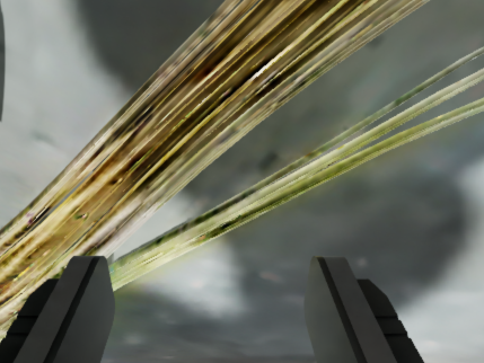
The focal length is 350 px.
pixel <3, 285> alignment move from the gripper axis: 4.9 inches left / 3.5 inches down.
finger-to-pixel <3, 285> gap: 6.9 inches.
